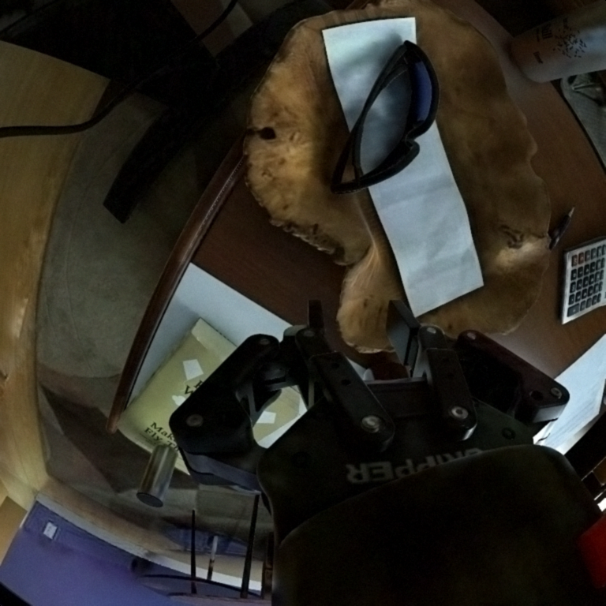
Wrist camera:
Tell me if the point at [438, 412] is beyond 10 centimetres from the camera. (Y/N)
Answer:
N
Tell me how far into the scene the black sunglasses seen at [420, 66] sits, measured from the camera. Give it in cm. Roughly is fine. Digits only.
Answer:
16
Do you think the point at [249, 489] or the cylinder seen at [163, 469] is closer to the camera?
Answer:
cylinder seen at [163, 469]
For this image, determine the depth of the silver can seen at [525, 54]. Give it in cm. Roughly is fine. Digits only.
Answer:
15
So which is further, the point at [217, 472] or the long black cable seen at [16, 131]?
Answer:
long black cable seen at [16, 131]
Depth reading at the point at [24, 428] in cm? Roughly is fine. Digits only.
Answer:
102
The point at [472, 506] — depth in cm? Roughly is fine. Digits only.
Answer:
3
Estimate the distance that separates the black sunglasses seen at [420, 66] and the point at [217, 472]. Give it in cm. Roughly is fine. Digits only.
Answer:
27
